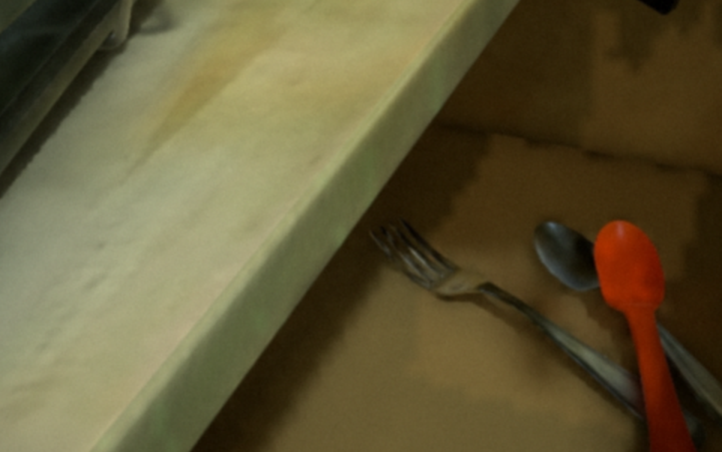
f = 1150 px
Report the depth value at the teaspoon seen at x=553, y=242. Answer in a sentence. Looking through the camera, the teaspoon seen at x=553, y=242 is about 624 millimeters away.
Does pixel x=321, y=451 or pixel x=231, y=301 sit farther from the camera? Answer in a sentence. Of the two, pixel x=321, y=451 and pixel x=231, y=301, the farther is pixel x=321, y=451.
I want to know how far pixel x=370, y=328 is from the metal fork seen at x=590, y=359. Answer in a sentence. In the real scene, pixel x=370, y=328 and the metal fork seen at x=590, y=359 are separated by 110 millimeters, point to point.
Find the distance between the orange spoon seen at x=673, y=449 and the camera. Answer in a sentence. Looking through the camera, the orange spoon seen at x=673, y=449 is about 493 millimeters away.
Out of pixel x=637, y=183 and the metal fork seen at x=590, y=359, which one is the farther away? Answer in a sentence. Measured from the camera, the farther of pixel x=637, y=183 and the metal fork seen at x=590, y=359 is pixel x=637, y=183.
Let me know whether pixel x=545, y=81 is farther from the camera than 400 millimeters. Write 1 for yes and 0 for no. 1
